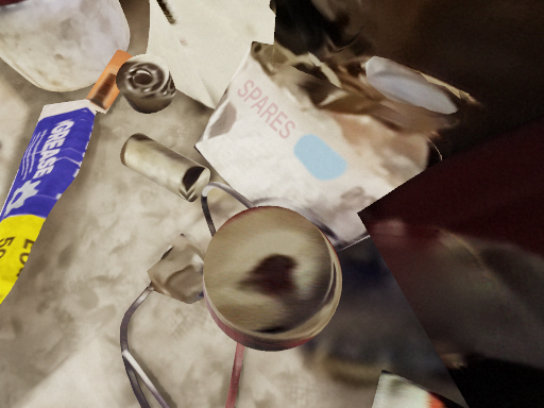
the camera and the metal cylinder @ (164, 162) less than 70 cm apart?
Answer:
Yep
Estimate depth: the bearing @ (145, 75).
Answer:
Looking through the camera, the bearing @ (145, 75) is about 37.7 cm away.
Which object has the greater depth, the point at (311, 103) or the grease tube @ (56, 162)?
Answer:
Of the point at (311, 103) and the grease tube @ (56, 162), the camera is farther from the grease tube @ (56, 162).
Distance between the metal cylinder @ (164, 162) and the bearing @ (145, 75) please
Answer:
distance from the metal cylinder @ (164, 162) to the bearing @ (145, 75) is roughly 10.8 cm
For this image, determine the depth of the dark cable @ (123, 332).
Answer:
The range from the camera to the dark cable @ (123, 332) is 30.0 cm.
What's the distance from my viewpoint to the point at (12, 39)?
Answer:
From where the picture was taken, the point at (12, 39) is about 33.0 cm away.
